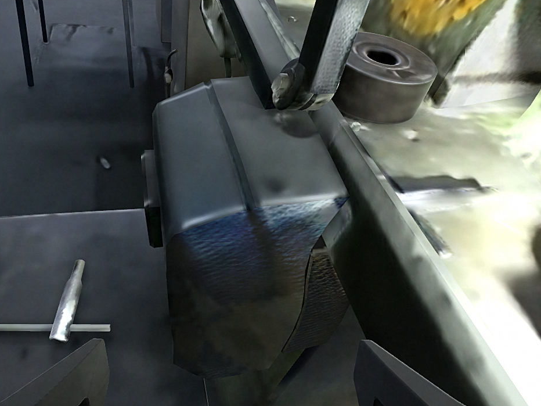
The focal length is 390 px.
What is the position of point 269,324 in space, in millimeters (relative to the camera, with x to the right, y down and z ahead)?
(-2, 99, 308)

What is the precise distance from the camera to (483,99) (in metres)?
0.397

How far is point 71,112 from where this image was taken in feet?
4.946

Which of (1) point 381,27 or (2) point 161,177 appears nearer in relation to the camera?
(2) point 161,177

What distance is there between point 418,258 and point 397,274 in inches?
0.65

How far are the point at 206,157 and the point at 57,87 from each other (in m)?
1.704

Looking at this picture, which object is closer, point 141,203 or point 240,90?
point 240,90

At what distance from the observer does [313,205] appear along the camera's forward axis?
0.202 metres

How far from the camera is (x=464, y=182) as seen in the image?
0.322 metres

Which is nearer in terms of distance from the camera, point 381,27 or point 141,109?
point 381,27

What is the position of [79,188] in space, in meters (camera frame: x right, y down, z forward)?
(-0.633, -0.048, 1.233)

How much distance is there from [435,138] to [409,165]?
5.2 cm

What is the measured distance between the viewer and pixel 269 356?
35.1 centimetres

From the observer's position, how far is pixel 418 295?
0.178 m

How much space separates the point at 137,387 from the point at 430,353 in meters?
0.281

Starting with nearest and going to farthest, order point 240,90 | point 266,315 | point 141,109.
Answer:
point 240,90, point 266,315, point 141,109

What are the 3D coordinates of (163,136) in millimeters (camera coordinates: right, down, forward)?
(-68, -42, 242)

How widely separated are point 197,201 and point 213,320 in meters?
0.112

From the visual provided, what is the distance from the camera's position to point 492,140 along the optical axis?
0.368m

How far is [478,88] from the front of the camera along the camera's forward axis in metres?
0.387

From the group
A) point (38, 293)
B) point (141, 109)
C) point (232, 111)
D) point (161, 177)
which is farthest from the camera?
point (141, 109)

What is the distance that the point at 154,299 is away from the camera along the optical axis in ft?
1.350

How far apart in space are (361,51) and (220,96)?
0.547ft
